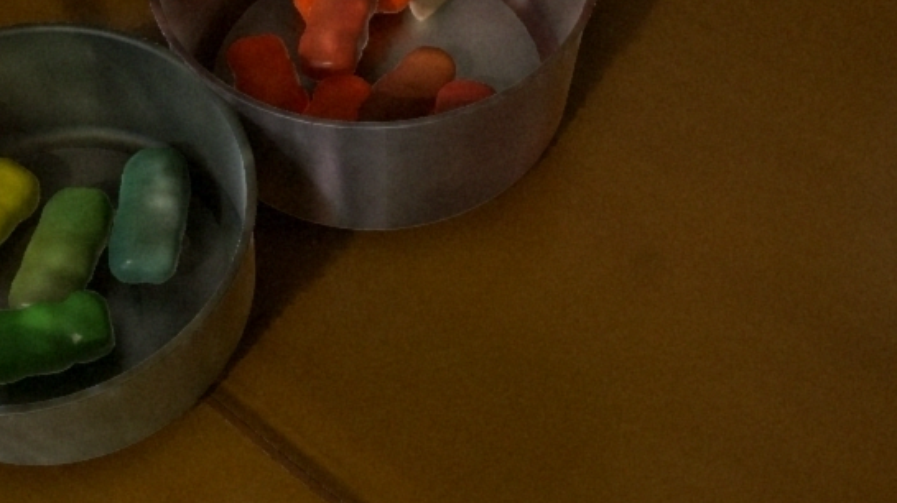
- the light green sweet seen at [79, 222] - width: 0.01 m.
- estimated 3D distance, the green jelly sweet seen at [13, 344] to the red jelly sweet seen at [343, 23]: 0.08 m.
